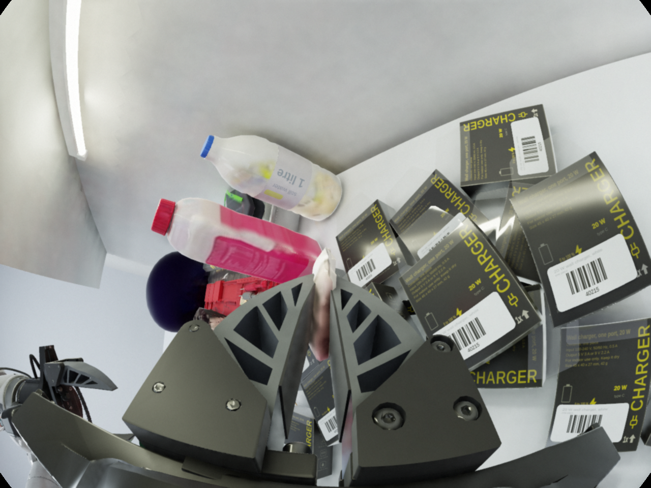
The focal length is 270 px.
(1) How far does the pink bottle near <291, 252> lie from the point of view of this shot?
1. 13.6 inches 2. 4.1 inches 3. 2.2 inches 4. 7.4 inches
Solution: 1
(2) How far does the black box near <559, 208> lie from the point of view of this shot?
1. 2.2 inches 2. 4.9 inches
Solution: 2
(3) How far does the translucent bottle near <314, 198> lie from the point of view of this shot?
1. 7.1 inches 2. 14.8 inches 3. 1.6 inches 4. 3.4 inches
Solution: 2
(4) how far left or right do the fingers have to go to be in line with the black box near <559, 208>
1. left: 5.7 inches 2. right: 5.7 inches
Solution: 2
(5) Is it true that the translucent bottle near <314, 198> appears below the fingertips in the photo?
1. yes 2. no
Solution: 2
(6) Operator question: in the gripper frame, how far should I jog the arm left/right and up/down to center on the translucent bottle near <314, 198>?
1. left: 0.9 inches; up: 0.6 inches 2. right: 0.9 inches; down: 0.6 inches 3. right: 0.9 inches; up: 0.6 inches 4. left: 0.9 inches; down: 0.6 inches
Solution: 4
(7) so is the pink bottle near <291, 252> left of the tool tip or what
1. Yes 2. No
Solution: 1
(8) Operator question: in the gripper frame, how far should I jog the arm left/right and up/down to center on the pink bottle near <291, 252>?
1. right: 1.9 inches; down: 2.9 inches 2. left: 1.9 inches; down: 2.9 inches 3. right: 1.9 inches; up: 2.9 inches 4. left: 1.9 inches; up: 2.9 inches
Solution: 2
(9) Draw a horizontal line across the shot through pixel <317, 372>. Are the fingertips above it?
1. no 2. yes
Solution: 2
